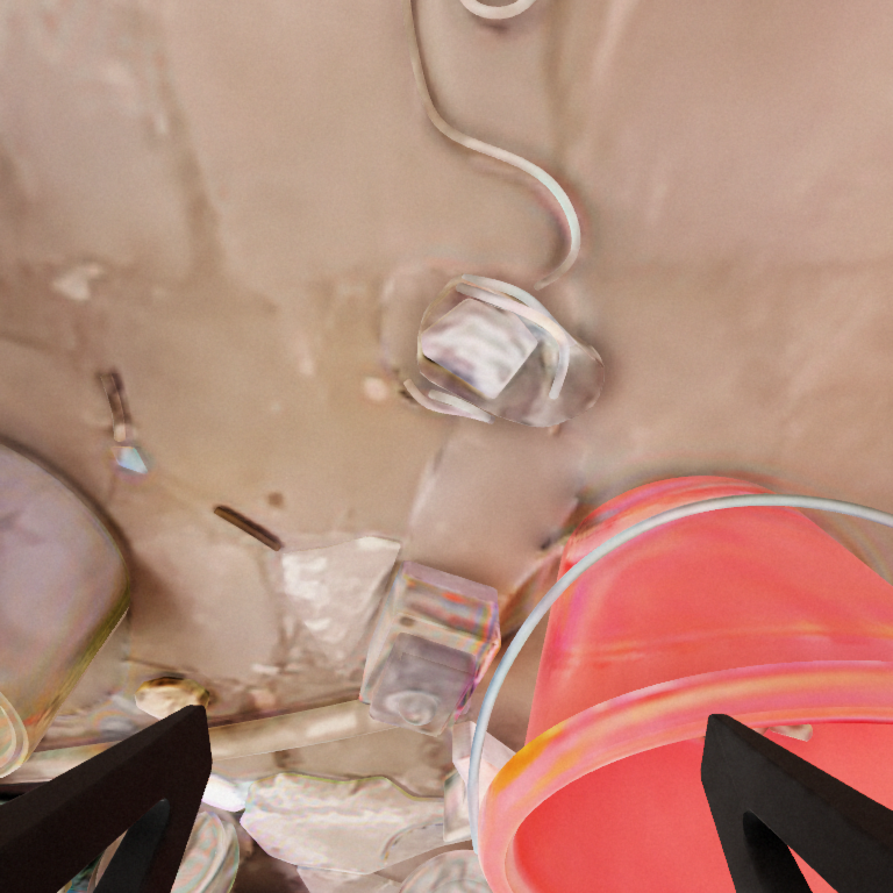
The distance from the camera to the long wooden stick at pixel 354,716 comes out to thirty-four centimetres.
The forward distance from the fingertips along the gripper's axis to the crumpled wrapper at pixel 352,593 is eighteen centimetres.
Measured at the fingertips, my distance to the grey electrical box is sixteen centimetres.
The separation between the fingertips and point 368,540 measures eighteen centimetres.
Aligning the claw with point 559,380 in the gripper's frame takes four centimetres to the right and five centimetres up.
